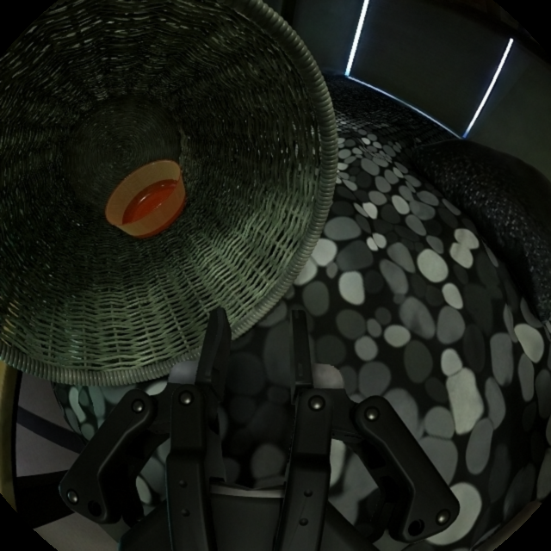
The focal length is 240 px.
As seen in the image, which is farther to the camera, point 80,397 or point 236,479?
point 80,397

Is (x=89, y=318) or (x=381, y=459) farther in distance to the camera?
(x=89, y=318)

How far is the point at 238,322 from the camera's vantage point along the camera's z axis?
21.3 cm

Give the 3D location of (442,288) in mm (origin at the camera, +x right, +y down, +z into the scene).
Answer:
(244, 19, 294)

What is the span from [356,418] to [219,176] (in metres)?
0.277

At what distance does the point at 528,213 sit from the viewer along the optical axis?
0.912 feet

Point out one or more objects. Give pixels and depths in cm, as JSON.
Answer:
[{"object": "wicker trash can", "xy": [128, 107], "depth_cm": 22.9}, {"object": "black pillow", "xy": [493, 176], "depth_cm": 32.4}]

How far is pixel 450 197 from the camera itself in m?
0.402

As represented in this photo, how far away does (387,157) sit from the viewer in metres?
0.469

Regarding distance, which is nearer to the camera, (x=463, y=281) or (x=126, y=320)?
(x=126, y=320)

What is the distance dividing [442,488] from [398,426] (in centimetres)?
2.9

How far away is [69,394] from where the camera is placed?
0.663 ft

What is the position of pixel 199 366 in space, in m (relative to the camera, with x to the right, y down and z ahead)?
(-0.028, 0.034, 0.082)

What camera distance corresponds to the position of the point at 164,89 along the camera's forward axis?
0.655 feet

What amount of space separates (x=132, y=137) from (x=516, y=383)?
2.173 feet

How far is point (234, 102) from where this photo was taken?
17.9 cm

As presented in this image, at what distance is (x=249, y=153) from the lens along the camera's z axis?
8.44 inches

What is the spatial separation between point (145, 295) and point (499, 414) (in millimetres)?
465
